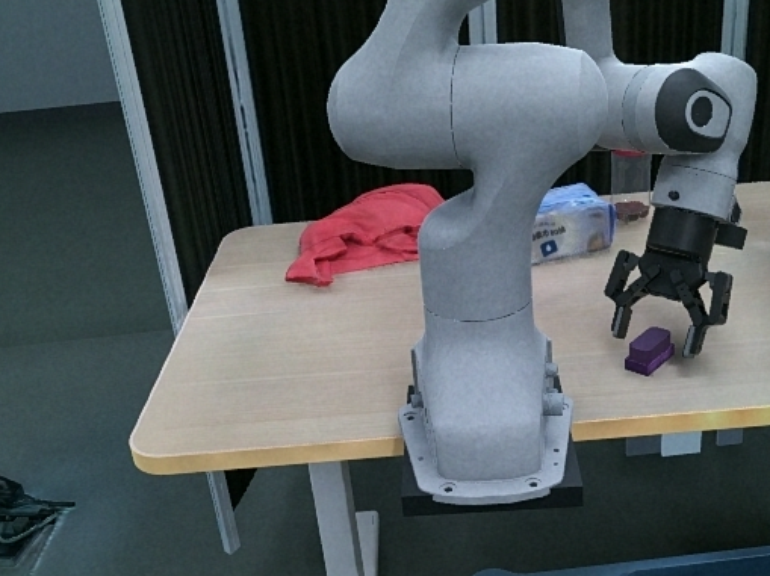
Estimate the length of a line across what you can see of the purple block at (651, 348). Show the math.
Actual size ≈ 6.8 cm
Endpoints: (627, 370), (670, 333)
Size in pixels = √((670 - 627)² + (370 - 333)²) = 57 px
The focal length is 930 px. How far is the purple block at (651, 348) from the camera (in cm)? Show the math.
Depth = focal length · actual size / size in pixels = 930 · 6.8 / 57 = 110.9 cm
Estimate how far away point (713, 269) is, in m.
1.32
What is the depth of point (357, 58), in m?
0.84
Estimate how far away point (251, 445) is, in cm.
102.3
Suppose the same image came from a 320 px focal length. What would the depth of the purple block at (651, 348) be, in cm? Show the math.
Depth = focal length · actual size / size in pixels = 320 · 6.8 / 57 = 38.2 cm
